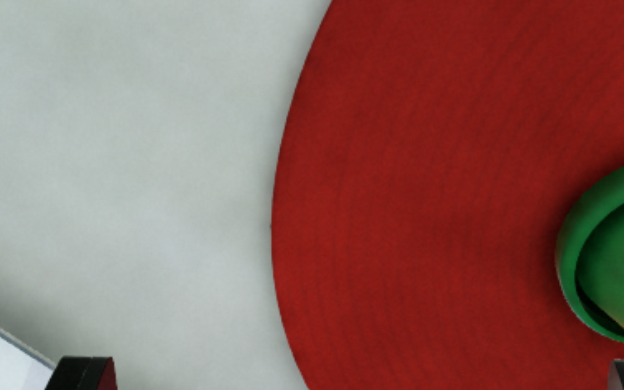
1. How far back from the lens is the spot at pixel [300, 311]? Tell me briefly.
0.330 metres, roughly.
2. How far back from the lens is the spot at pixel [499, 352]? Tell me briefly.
0.340 metres, roughly.
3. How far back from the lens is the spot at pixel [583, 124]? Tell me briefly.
0.290 metres, roughly.
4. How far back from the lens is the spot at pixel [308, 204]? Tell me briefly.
0.307 metres, roughly.
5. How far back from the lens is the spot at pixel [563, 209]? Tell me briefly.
0.307 metres, roughly.
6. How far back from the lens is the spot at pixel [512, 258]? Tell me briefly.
0.317 metres, roughly.
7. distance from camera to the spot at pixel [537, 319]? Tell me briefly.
0.331 metres from the camera.
